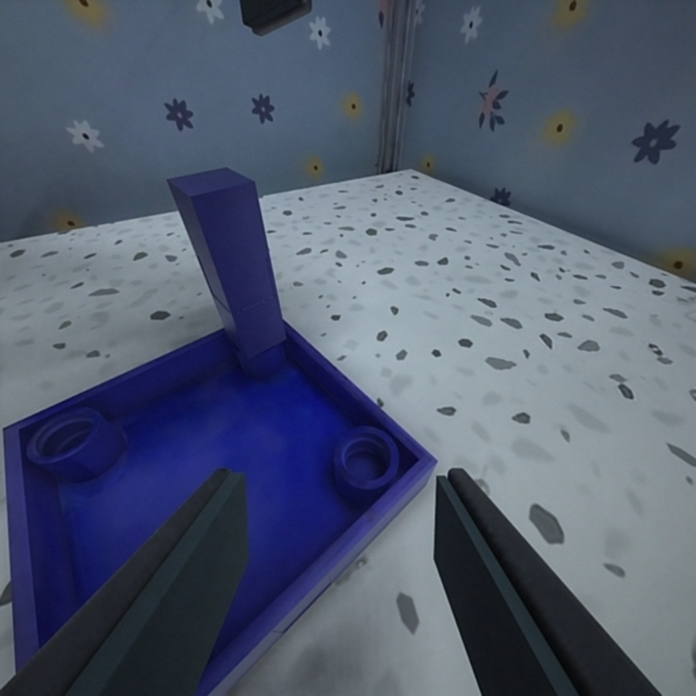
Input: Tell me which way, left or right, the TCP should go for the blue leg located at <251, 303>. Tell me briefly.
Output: Hmm, left.
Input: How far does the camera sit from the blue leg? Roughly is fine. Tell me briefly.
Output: I'd estimate 17 centimetres.
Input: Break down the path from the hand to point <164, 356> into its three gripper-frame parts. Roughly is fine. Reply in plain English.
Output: To get to point <164, 356>: 12 centimetres to the left, 2 centimetres up and 13 centimetres forward.
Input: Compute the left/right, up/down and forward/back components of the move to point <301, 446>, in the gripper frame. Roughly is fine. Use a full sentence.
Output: Move 3 centimetres to the left, 3 centimetres down and 11 centimetres forward.
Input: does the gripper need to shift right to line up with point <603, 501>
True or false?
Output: True
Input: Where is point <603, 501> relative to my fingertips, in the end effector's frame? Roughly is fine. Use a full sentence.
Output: The gripper should go 14 centimetres to the right, 6 centimetres down and 9 centimetres forward.
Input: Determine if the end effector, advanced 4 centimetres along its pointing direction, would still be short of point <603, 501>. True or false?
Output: True
